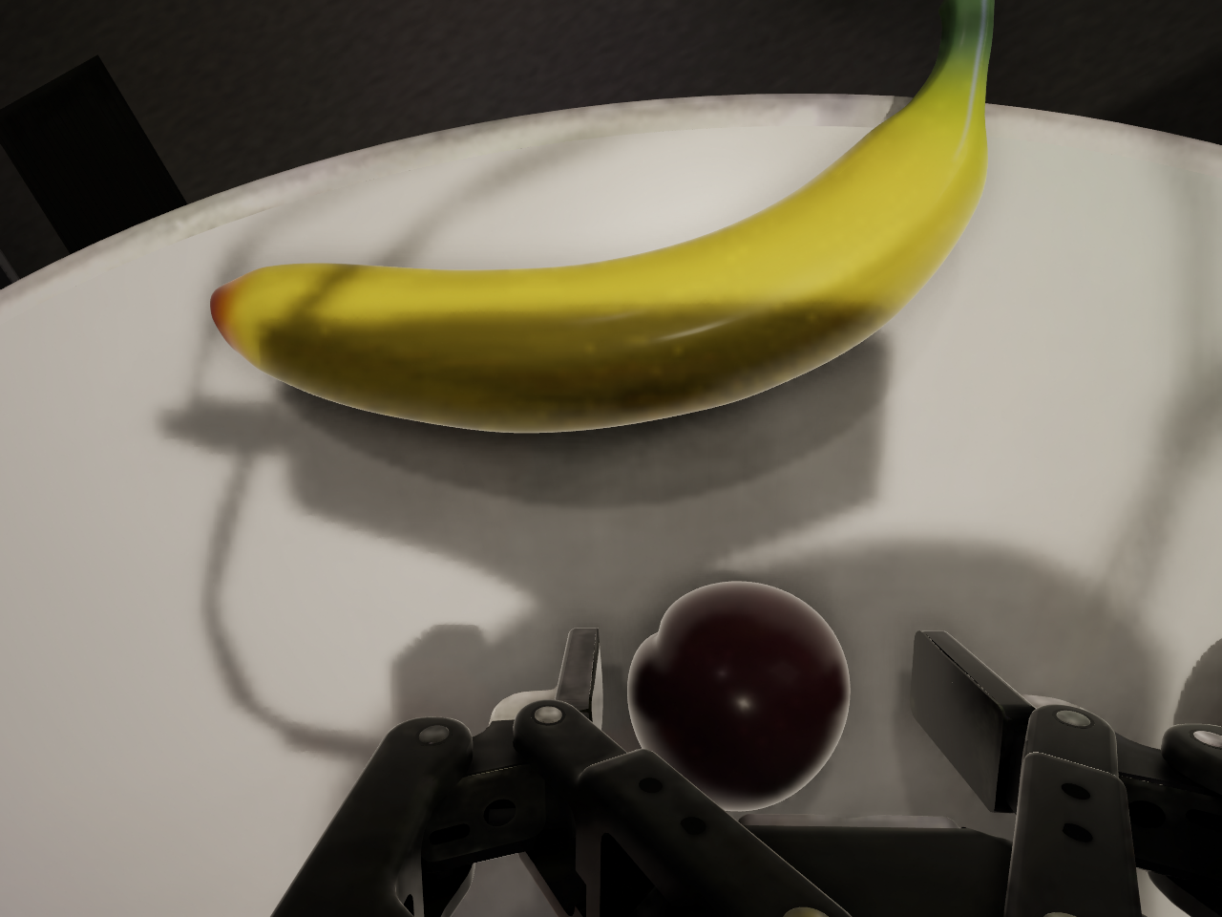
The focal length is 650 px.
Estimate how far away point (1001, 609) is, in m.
0.176
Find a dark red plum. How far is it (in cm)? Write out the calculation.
Pixel: (699, 679)
Edge pixels: (659, 627), (830, 755)
Span in the image = √((830 - 659)² + (755 - 627)²) = 214 px
Real span ≈ 4.3 cm
Distance = focal length · real span / span in the image = 650 · 4.3 / 214 = 13.1 cm
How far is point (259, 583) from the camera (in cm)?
17.6
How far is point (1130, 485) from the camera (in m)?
0.171
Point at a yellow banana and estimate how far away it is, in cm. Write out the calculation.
Pixel: (513, 345)
Edge pixels: (330, 400), (986, 143)
Span in the image = √((986 - 330)² + (400 - 143)²) = 705 px
Real span ≈ 14.6 cm
Distance = focal length · real span / span in the image = 650 · 14.6 / 705 = 13.5 cm
